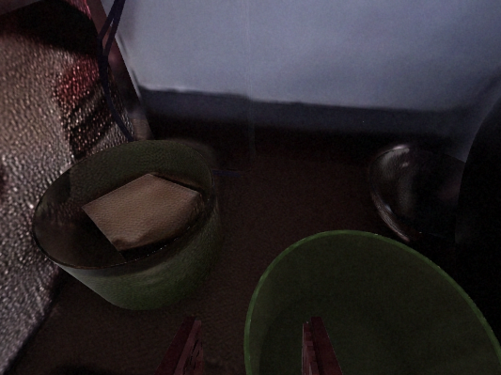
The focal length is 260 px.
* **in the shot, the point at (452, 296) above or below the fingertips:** above
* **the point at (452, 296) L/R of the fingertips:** right
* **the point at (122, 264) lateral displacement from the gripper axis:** left: 3 inches
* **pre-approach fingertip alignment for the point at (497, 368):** right: 4 inches / down: 1 inch
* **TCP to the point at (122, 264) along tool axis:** 2 inches
